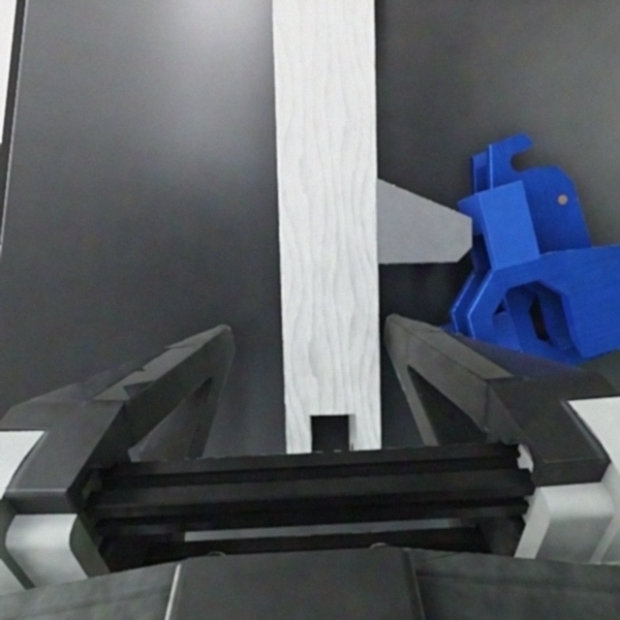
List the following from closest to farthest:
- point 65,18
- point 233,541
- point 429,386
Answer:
1. point 233,541
2. point 429,386
3. point 65,18

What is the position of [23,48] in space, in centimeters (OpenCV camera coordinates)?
(-11.5, -10.5, 17.4)

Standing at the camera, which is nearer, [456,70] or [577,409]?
[577,409]

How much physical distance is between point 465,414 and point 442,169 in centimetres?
10.7

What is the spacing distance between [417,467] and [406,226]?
3.55 inches

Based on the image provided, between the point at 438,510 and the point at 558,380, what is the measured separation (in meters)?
0.035

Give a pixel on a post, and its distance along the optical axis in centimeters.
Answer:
[319,210], 15.2 centimeters

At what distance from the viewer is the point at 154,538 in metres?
0.103

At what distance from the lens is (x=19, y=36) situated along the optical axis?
0.174m

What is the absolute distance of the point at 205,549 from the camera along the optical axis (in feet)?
0.335

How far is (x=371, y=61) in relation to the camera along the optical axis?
0.486ft

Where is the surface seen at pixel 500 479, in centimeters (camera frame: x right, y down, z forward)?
(3.5, 3.1, 8.0)

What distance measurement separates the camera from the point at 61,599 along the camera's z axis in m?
0.057

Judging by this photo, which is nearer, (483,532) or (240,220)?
(483,532)

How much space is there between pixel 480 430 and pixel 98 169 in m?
0.174

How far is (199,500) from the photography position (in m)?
0.080

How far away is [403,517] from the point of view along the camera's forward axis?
3.29 inches

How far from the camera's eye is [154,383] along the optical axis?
0.101 meters
